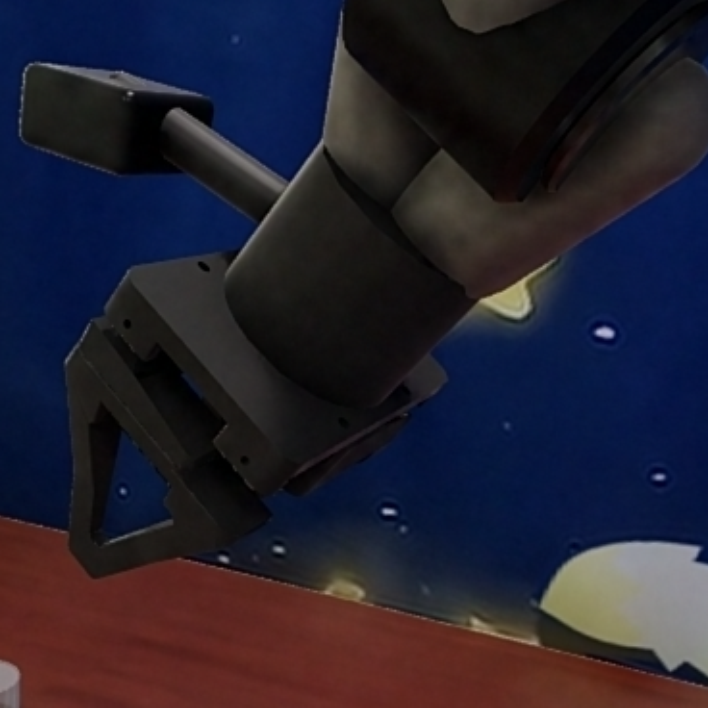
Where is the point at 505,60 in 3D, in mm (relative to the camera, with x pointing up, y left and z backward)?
(49, -25, -160)

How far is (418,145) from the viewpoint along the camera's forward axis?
0.210m

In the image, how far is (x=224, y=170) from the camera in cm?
24.8

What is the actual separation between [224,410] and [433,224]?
6.4 centimetres

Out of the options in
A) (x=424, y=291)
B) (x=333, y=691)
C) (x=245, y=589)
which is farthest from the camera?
(x=245, y=589)

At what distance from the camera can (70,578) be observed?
0.513m

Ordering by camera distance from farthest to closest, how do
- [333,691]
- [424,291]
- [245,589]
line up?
[245,589]
[333,691]
[424,291]

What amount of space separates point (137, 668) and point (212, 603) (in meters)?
0.080

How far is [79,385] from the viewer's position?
0.755 ft

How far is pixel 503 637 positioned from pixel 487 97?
429 mm

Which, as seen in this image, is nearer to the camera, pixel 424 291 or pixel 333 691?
pixel 424 291

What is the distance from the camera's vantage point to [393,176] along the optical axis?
8.45 inches

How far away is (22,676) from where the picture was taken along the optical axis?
41.7 centimetres

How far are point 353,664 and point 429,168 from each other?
340 mm

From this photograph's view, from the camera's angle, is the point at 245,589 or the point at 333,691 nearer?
the point at 333,691

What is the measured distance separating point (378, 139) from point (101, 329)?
82 mm

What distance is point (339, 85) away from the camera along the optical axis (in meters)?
0.211

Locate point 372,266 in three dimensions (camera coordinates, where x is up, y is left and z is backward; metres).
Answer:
(0.020, -0.004, -0.212)

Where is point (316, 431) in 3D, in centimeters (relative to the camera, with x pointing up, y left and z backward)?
(-1.9, 0.9, -21.9)

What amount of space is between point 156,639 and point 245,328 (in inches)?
11.77

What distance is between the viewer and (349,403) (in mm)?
235

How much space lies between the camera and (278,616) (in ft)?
1.677
